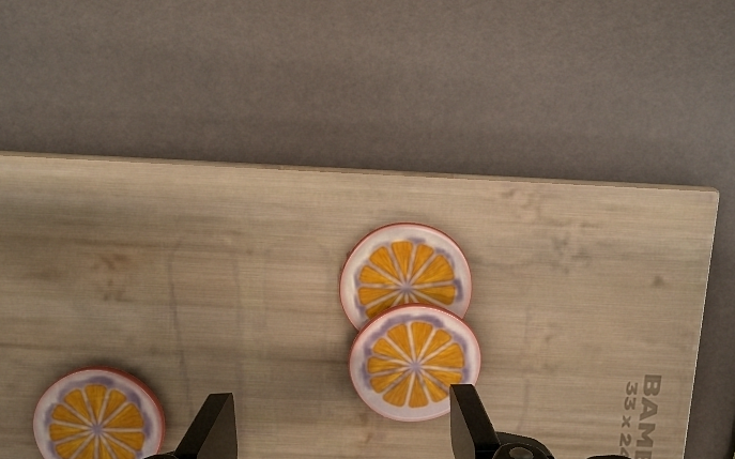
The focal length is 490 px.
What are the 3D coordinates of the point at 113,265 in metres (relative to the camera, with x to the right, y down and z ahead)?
(-0.108, 0.015, 0.206)

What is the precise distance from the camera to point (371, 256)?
0.204 m

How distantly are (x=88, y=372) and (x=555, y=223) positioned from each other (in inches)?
8.24

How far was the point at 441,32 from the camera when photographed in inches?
8.46

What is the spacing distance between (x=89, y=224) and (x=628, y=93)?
0.242m

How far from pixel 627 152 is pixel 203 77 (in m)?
0.194

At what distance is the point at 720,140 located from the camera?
225 millimetres

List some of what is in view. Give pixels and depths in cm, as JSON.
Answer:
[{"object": "orange slice", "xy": [412, 341], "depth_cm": 20.5}]

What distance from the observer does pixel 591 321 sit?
0.215 m

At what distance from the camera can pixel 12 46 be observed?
21.0 centimetres

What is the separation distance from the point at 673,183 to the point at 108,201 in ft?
0.821

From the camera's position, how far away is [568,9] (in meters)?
0.215

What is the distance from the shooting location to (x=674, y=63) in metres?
0.220

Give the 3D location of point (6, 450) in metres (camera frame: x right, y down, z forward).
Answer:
(-0.160, 0.098, 0.215)

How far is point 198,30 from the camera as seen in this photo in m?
0.211
